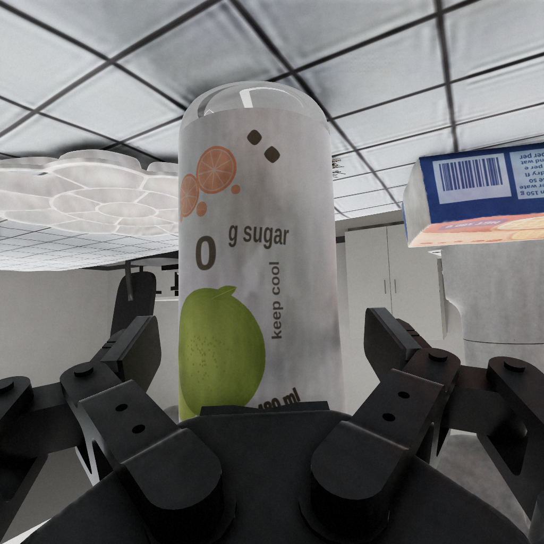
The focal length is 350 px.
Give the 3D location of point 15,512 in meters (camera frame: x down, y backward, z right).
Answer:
(0.057, -0.084, -0.061)

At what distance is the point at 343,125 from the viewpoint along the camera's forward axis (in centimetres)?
16.5

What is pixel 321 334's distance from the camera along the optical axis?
0.404 feet

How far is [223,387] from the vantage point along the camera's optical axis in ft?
0.376

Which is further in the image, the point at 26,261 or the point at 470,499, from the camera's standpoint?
the point at 26,261

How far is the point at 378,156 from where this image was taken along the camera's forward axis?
0.203 m

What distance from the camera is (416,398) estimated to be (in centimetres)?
7.6

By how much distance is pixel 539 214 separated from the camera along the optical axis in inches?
7.40

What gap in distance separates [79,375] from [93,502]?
43mm

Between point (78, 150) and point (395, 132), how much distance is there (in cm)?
16.1

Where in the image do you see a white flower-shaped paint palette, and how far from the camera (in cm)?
[124,188], 20.6 cm

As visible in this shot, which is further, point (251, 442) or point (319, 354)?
point (319, 354)

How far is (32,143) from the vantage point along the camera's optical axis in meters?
0.165

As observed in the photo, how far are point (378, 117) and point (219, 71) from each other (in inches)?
2.98

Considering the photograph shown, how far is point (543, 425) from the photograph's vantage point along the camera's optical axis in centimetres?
7.5

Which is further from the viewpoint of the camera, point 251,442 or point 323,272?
point 323,272

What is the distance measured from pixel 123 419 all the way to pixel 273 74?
12.0cm

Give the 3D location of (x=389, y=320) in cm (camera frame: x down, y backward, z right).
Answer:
(1.8, -12.9, 4.3)
